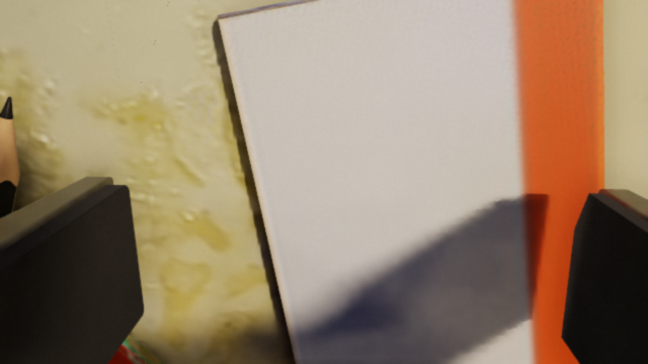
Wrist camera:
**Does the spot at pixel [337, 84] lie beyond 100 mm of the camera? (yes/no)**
no

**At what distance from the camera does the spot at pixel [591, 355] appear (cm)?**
about 6.5 cm

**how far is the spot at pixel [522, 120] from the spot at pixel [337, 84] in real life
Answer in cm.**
about 3.1 cm

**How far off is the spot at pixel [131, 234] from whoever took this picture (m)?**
about 0.072 m

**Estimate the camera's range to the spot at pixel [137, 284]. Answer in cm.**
about 7.4 cm

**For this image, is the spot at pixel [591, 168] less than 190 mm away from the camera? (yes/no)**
yes

